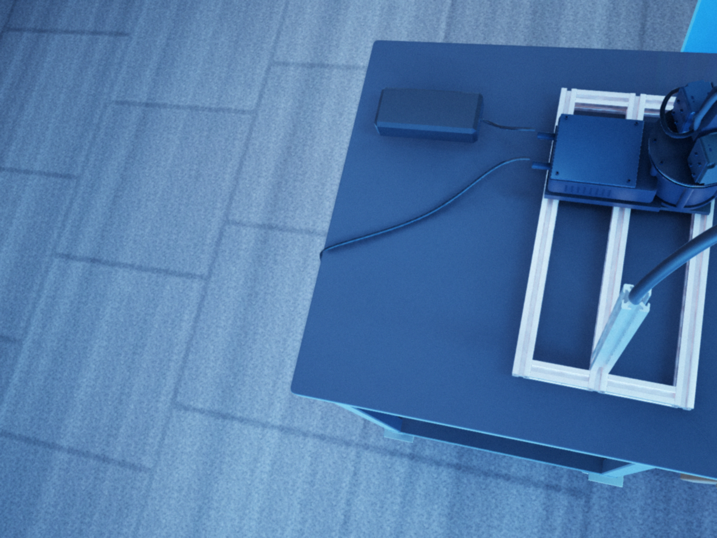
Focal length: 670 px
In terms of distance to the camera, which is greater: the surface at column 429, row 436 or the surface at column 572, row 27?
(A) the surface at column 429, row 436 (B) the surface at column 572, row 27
(B)
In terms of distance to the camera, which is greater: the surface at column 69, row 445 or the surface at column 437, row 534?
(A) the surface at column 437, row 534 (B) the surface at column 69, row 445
(B)
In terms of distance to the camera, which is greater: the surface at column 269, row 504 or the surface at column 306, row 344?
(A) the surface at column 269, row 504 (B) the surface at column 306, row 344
(A)
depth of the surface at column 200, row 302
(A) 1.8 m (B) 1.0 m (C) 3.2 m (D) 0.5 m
(A)
